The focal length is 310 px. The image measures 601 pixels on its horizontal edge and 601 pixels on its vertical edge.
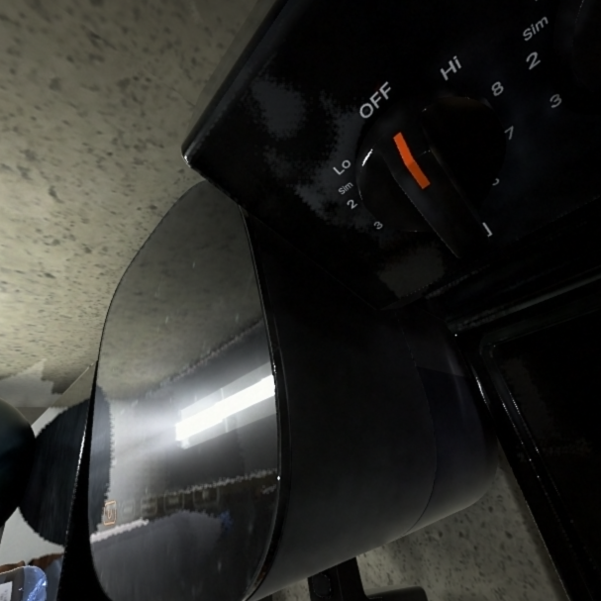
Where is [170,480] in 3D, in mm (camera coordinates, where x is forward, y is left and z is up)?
(168, 72, -100)

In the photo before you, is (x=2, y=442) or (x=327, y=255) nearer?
(x=327, y=255)

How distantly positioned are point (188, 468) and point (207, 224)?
143 millimetres

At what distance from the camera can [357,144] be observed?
0.399 feet

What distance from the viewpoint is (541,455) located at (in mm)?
245

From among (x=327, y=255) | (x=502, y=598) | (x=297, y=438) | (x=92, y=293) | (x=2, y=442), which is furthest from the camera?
(x=2, y=442)

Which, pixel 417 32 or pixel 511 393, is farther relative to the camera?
pixel 511 393

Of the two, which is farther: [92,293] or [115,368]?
[92,293]

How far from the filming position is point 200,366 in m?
0.17

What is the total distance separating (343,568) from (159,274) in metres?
0.27

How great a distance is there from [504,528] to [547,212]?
0.996 ft

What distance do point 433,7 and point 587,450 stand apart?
0.29 metres

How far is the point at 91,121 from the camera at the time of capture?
212 mm

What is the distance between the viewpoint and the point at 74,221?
0.921 feet

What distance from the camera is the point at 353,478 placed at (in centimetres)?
14.5

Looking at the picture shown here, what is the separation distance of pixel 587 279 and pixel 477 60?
22.7 cm

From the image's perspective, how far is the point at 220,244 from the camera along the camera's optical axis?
0.18 meters

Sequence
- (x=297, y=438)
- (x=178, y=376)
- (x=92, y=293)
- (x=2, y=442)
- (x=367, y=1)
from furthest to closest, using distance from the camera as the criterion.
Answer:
(x=2, y=442) > (x=92, y=293) > (x=178, y=376) > (x=297, y=438) > (x=367, y=1)

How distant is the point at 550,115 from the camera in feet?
0.37

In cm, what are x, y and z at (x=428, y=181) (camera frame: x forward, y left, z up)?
(9.5, -3.8, 3.6)

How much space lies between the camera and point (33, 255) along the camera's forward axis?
1.012 feet

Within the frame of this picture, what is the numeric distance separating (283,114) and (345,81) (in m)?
0.02

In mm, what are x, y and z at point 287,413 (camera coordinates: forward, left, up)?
(126, 6, -47)
